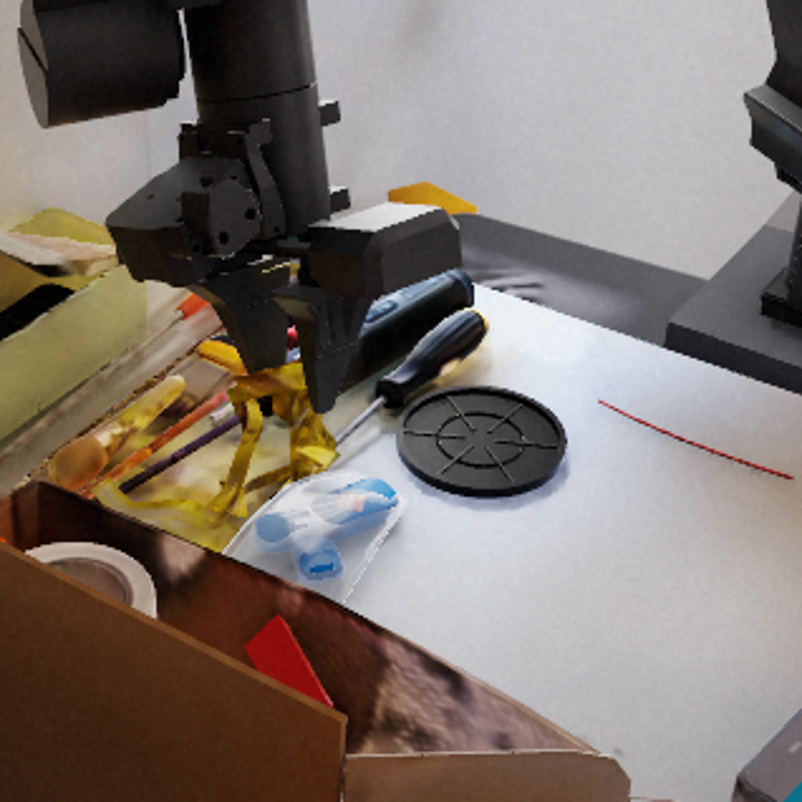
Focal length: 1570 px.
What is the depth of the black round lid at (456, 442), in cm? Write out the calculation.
True size ≈ 9.0 cm
Endpoints: (395, 442), (566, 442)
Size in pixels = 566 − 395 = 171 px
Distance = focal length × true size ÷ size in pixels = 1570 × 9.0 ÷ 171 = 82.6 cm
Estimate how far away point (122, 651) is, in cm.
33.2
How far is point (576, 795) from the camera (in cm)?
32.9
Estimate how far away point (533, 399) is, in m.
0.865
